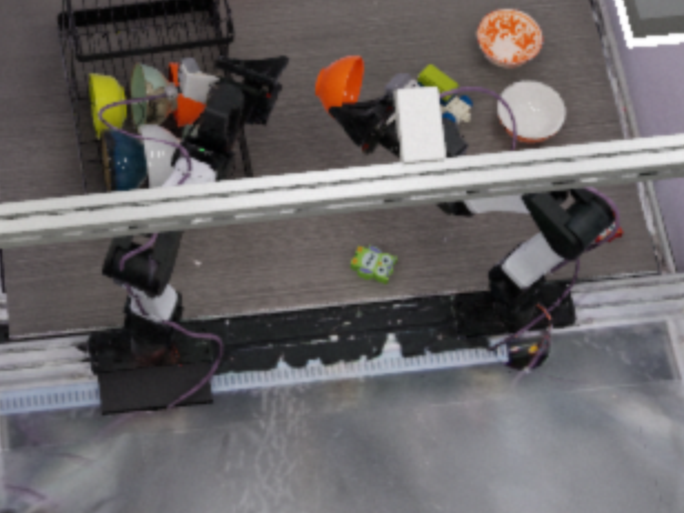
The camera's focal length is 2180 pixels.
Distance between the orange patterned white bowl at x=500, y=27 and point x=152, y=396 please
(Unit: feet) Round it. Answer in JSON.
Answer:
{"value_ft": 3}
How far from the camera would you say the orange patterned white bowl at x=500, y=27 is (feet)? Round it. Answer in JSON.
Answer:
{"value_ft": 13}
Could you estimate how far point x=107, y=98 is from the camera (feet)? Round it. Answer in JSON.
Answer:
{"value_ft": 12}
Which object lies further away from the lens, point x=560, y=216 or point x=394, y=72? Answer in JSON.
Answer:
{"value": "point x=394, y=72"}
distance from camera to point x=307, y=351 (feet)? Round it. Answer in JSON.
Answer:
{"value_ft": 12}
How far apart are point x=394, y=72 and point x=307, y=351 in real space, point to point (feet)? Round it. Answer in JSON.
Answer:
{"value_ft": 2}
